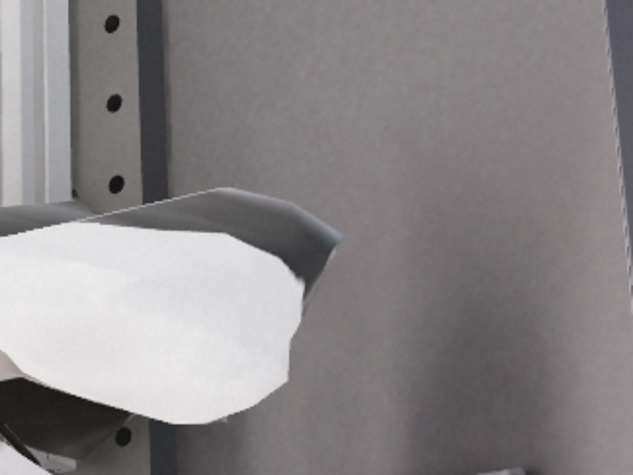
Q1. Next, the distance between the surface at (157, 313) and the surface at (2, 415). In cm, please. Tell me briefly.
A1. The 3D distance between the surface at (157, 313) and the surface at (2, 415) comes to 14.9 centimetres.

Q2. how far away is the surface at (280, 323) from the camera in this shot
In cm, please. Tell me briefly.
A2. The depth of the surface at (280, 323) is 74.1 centimetres.

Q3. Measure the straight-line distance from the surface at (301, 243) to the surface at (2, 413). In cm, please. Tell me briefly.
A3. Straight-line distance, the surface at (301, 243) to the surface at (2, 413): 12.1 centimetres.

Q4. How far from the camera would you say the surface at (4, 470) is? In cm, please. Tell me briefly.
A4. Looking through the camera, the surface at (4, 470) is about 75.2 centimetres away.

